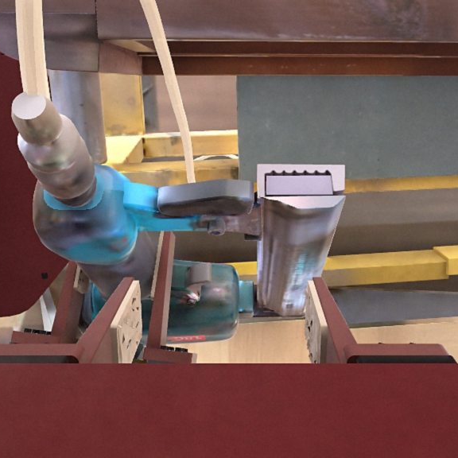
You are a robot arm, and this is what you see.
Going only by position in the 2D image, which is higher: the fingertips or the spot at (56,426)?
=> The fingertips are higher in the 2D image.
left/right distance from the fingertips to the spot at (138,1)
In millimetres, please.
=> The lateral move that lines the hand up with the spot at (138,1) is 55 millimetres left.
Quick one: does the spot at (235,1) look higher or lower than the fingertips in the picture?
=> The spot at (235,1) is higher in the picture.
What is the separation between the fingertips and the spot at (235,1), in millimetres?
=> The spot at (235,1) sits 214 millimetres from the gripper's fingertips.
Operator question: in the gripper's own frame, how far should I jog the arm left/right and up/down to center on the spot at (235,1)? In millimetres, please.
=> To line the gripper up with the spot at (235,1) in its own frame, it should move 3 millimetres right and 122 millimetres up.
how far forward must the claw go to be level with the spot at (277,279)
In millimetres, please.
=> The approach depth from the fingertips to the spot at (277,279) is about 117 millimetres.
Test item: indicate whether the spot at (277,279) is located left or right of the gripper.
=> With the gripper as reference, the spot at (277,279) sits to the right.
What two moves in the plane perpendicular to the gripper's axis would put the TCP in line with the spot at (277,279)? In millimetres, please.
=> To line the gripper up with the spot at (277,279) in its own frame, it should move 27 millimetres right and 33 millimetres down.
